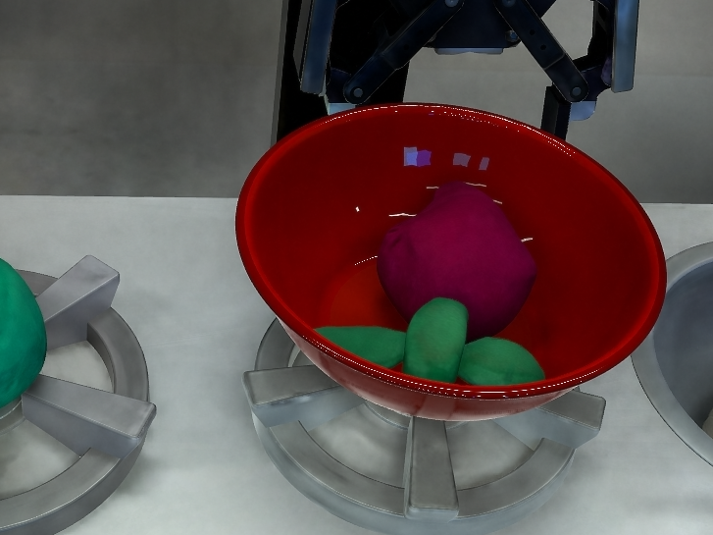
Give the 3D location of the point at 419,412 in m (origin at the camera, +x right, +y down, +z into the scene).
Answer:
(0.021, 0.050, 0.429)

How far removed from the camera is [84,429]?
0.446 metres

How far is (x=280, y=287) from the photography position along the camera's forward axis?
47.3 cm

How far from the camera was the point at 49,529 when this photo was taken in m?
0.434

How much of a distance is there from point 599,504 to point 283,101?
16.34 inches

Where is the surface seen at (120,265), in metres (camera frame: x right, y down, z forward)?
(-0.101, -0.001, 0.538)

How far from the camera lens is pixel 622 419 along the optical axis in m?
0.507

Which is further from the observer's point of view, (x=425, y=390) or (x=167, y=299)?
(x=167, y=299)

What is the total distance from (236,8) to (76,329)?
41.86 inches

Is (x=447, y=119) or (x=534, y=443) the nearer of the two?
(x=534, y=443)

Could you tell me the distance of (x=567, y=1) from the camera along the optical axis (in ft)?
5.243

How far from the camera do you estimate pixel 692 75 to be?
59.22 inches

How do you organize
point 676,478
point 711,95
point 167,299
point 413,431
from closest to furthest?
point 413,431, point 676,478, point 167,299, point 711,95

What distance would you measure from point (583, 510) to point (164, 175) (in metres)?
0.858

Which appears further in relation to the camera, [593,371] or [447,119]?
[447,119]

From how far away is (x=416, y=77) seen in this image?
1437 mm

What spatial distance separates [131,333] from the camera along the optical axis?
1.620 feet

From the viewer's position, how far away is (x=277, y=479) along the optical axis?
0.465 m

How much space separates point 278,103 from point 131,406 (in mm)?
413

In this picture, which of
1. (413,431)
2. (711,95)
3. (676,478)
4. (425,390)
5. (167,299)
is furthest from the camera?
(711,95)

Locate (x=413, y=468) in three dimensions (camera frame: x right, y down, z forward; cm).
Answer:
(2.0, 7.1, 44.4)

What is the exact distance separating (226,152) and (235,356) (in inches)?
31.91

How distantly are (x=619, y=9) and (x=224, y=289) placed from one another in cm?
20.9
